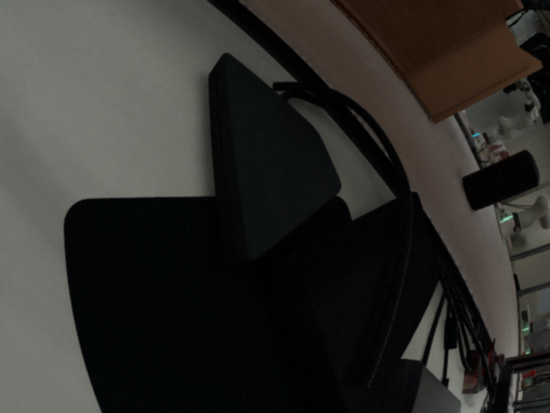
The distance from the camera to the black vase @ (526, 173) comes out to 38.8 cm.
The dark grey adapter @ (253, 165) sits 10.3 cm from the camera.
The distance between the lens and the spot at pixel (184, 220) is 10.0 cm.
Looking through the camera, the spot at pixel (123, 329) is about 7.2 cm away.
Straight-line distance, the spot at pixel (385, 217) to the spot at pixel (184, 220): 11.4 cm.
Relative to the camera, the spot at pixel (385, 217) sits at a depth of 14.9 cm.
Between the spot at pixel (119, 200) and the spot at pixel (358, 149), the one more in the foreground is the spot at pixel (119, 200).
